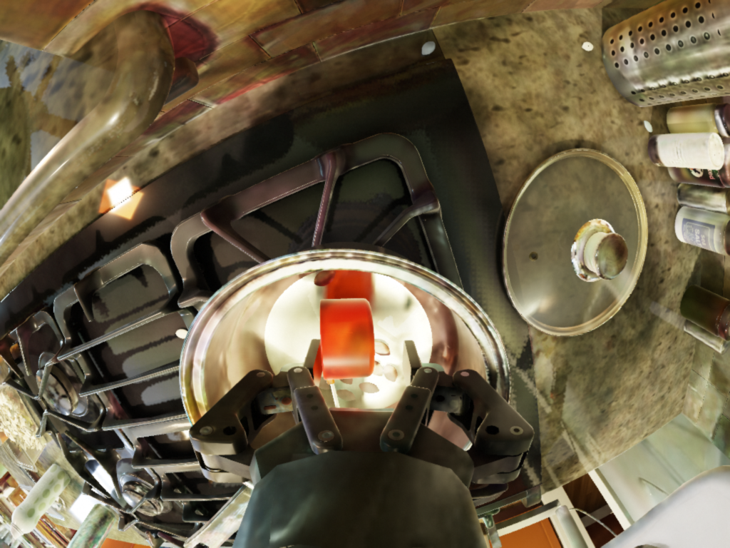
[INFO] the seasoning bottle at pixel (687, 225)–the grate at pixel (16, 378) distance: 956 millimetres.
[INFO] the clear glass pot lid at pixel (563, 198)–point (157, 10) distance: 319 millimetres.
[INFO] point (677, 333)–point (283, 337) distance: 510 millimetres.
